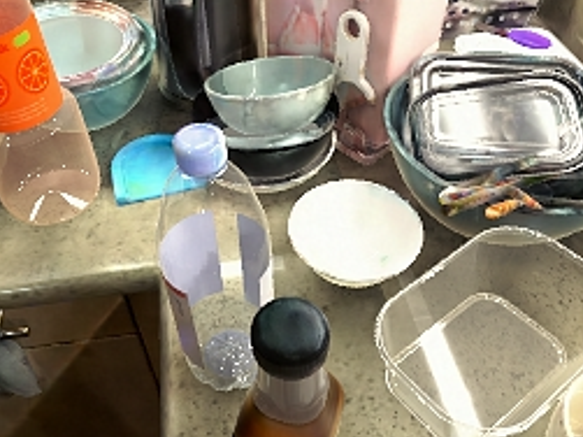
Camera distance of the black kitchen appliance near [196, 38]? (Unit: centimeters) Answer in JSON.
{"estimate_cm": 61.6}
Camera distance of the brown tea bottle near [305, 419]? (Unit: centimeters) Answer in JSON.
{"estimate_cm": 31.3}
distance camera point [12, 287]
(Unit: centimeters) Answer in JSON.
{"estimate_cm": 56.0}
